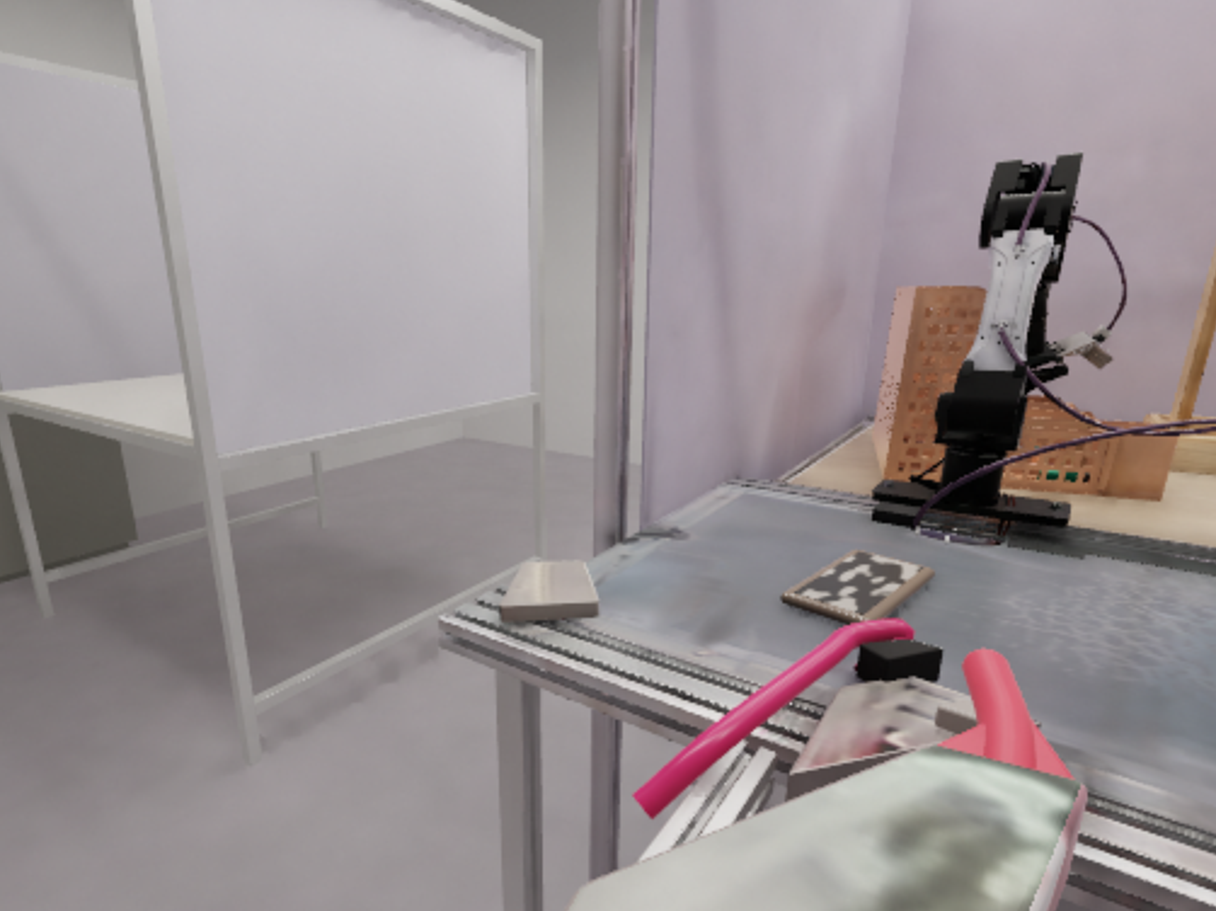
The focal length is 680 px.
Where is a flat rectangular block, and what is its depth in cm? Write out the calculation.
Pixel: (555, 589)
Endpoints: (506, 593), (593, 588)
Size in the image = √((593 - 506)² + (593 - 588)²) = 87 px
Actual size ≈ 7.7 cm
Distance = focal length · actual size / size in the image = 680 · 7.7 / 87 = 60.2 cm
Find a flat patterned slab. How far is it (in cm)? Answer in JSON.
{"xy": [856, 587], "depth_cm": 61.5}
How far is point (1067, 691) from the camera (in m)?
0.473
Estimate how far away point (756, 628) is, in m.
0.567
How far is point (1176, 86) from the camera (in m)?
1.185
